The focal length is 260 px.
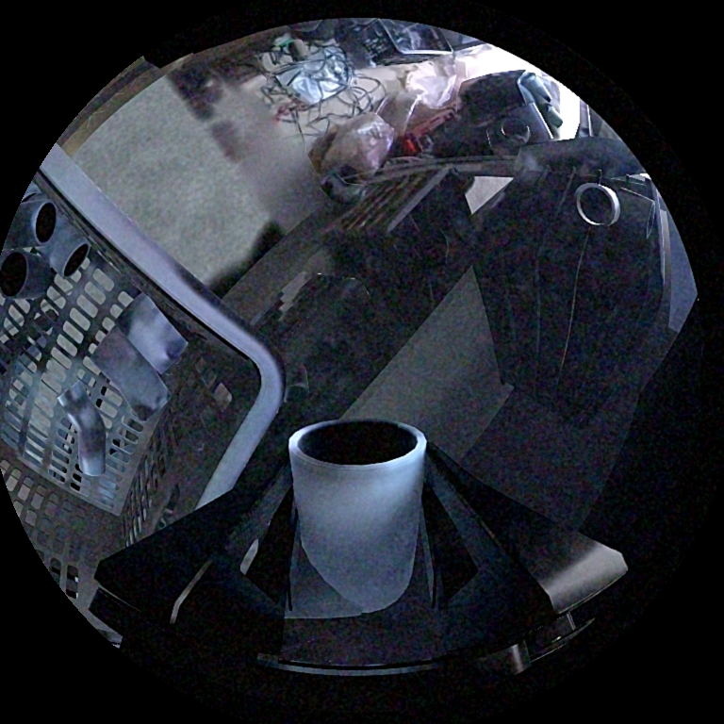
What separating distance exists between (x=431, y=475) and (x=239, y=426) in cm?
10.0

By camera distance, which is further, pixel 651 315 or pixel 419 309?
pixel 419 309

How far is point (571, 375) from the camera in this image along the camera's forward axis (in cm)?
28.5

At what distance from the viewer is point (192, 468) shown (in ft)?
0.430

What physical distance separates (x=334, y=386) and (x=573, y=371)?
48.9 cm

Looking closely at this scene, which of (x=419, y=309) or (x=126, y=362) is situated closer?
(x=126, y=362)

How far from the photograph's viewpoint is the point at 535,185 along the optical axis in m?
0.227

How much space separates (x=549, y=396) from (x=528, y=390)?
0.060 meters

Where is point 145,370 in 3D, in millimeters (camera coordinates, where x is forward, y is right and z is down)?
(178, -195, 7)

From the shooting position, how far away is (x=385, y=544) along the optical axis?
0.226 feet

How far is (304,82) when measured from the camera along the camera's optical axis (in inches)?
19.86

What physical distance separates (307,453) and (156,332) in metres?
0.186

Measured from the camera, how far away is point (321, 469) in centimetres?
6.7

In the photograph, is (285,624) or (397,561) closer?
(397,561)

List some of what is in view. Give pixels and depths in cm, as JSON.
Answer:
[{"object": "fitting", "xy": [377, 482], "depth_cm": 6.6}, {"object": "grey plastic basket", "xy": [131, 262], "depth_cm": 7.4}, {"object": "plastic bag", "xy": [358, 142], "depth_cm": 65.3}]

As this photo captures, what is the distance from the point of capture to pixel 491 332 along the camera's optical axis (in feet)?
1.222

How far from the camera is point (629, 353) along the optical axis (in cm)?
15.3

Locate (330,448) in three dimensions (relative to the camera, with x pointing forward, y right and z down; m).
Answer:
(0.108, -0.014, 0.037)
